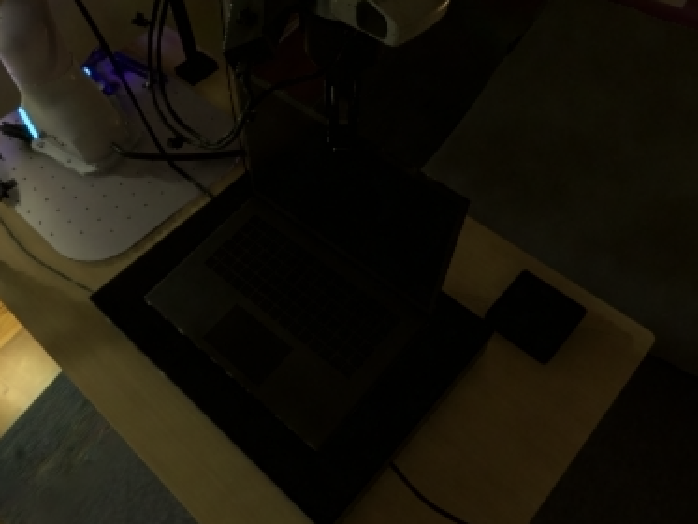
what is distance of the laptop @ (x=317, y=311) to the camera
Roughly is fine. 74 cm
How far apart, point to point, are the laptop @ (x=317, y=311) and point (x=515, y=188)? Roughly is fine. 102 cm
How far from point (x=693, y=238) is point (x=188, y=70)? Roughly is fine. 133 cm
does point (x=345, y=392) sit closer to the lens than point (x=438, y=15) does nope
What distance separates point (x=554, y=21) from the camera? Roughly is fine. 200 cm
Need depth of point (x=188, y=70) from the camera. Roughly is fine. 117 cm
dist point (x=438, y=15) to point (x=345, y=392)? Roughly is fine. 44 cm
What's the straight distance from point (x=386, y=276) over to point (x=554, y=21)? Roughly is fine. 166 cm
